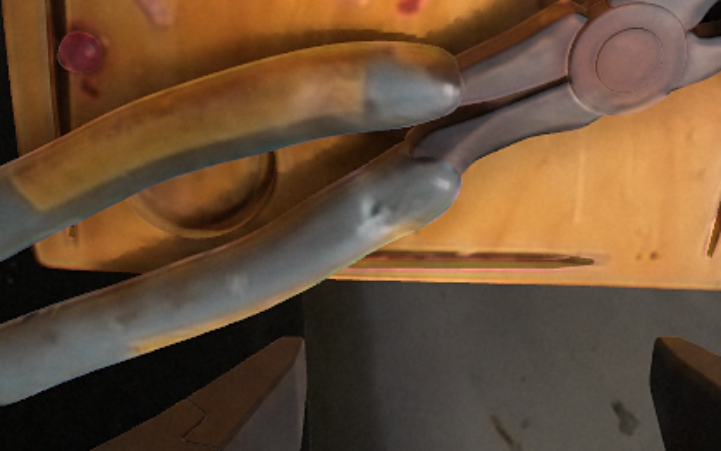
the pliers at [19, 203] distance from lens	22 cm
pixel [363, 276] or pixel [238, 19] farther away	Pixel [363, 276]
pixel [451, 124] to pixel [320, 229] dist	4 cm
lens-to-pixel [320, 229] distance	23 cm
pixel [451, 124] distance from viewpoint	22 cm
